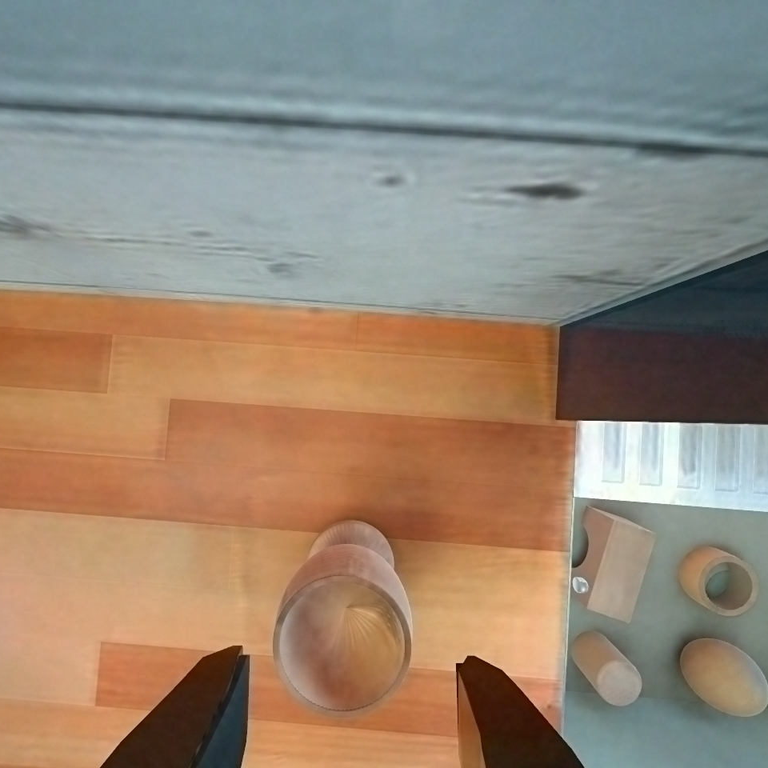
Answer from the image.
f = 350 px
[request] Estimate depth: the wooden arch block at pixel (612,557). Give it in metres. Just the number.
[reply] 0.229
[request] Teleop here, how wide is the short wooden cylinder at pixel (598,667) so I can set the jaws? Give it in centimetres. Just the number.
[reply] 2.9
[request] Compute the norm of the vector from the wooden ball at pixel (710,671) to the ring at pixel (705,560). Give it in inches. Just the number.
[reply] 2.6
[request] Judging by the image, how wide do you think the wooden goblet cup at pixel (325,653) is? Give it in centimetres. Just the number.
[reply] 4.4
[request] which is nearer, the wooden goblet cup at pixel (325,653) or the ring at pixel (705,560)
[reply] wooden goblet cup
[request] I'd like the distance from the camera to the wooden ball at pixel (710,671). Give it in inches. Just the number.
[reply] 8.9
